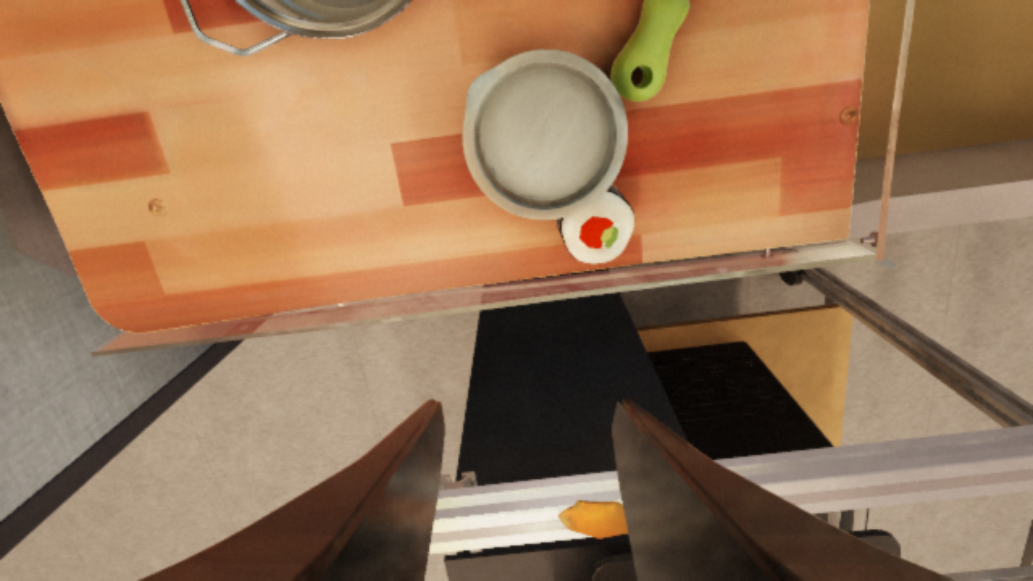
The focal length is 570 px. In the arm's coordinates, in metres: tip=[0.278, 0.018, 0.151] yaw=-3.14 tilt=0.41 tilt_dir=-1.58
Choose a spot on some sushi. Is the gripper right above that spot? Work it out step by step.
Sushi: at (599, 234)
Where the gripper would land: (521, 219)
Offset right in the picture ≈ 0.035 m
Offset up in the picture ≈ 0.001 m
Picture right, in the arm's axes = (cos(yaw), sin(yaw)) = (cos(-3.14), sin(-3.14)) = (-1.000, -0.002)
Picture up, in the arm's axes = (-sin(yaw), cos(yaw)) = (0.002, -1.000)
Move = offset right × picture right + offset up × picture up = 0.035 × (-1.000, -0.002) + 0.001 × (0.002, -1.000) = (-0.035, -0.001) m
Target = tip + move = (0.278, 0.018) + (-0.035, -0.001) = (0.243, 0.017) m
Distance to move = √((-0.035)² + (-0.001)²) = 0.035 m
Lined up (within 0.02 m)? 0.035 ≥ 0.02, so no
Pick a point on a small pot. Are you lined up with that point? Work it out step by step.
Small pot: at (541, 107)
Where the gripper would land: (521, 219)
Offset right in the picture ≈ 0.008 m
Offset up in the picture ≈ 0.055 m
Picture right, in the arm's axes = (cos(yaw), sin(yaw)) = (cos(-3.14), sin(-3.14)) = (-1.000, -0.002)
Picture up, in the arm's axes = (-sin(yaw), cos(yaw)) = (0.002, -1.000)
Move = offset right × picture right + offset up × picture up = 0.008 × (-1.000, -0.002) + 0.055 × (0.002, -1.000) = (-0.008, -0.055) m
Target = tip + move = (0.278, 0.018) + (-0.008, -0.055) = (0.270, -0.037) m
Distance to move = √((-0.008)² + (-0.055)²) = 0.056 m
Lined up (within 0.02 m)? 0.056 ≥ 0.02, so no
